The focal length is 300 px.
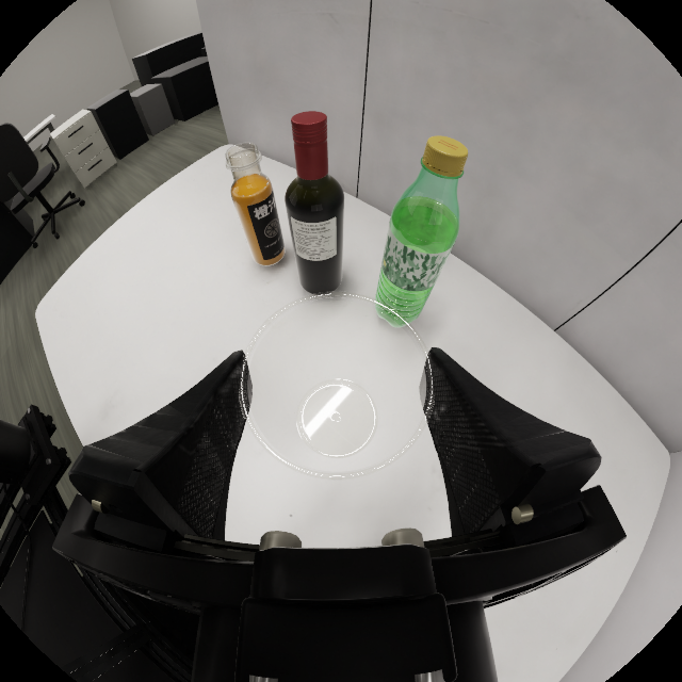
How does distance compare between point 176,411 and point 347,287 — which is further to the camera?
point 347,287

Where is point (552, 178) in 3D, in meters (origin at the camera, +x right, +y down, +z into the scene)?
(0.230, -0.177, 0.232)

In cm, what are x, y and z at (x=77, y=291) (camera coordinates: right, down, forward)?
(-50.6, -9.5, 40.7)

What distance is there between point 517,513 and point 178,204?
2.115 ft

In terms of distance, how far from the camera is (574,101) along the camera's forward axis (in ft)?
0.489

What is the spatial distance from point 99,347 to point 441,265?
0.492 m

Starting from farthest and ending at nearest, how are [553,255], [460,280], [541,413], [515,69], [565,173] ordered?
[460,280]
[541,413]
[553,255]
[565,173]
[515,69]

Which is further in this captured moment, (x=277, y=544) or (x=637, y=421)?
(x=637, y=421)

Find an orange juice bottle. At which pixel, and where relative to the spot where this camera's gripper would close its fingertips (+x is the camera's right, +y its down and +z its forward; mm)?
(249, 184), offset (-99, -183, 169)

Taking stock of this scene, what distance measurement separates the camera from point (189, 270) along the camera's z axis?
0.416 meters

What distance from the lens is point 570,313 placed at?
0.338 meters

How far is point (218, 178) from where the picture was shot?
51.4 centimetres

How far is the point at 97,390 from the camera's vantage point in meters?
0.334

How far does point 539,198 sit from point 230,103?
61.2cm

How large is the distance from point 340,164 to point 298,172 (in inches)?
10.00

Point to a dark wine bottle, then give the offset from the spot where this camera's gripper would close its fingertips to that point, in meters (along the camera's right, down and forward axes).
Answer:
(323, 215), offset (-0.015, -0.129, 0.146)

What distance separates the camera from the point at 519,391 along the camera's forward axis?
1.125ft

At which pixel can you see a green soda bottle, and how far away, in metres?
(436, 221), 0.207 metres

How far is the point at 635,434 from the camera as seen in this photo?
306 mm

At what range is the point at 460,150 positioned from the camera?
0.535 feet

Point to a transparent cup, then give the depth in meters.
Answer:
[337,418], 0.189 meters
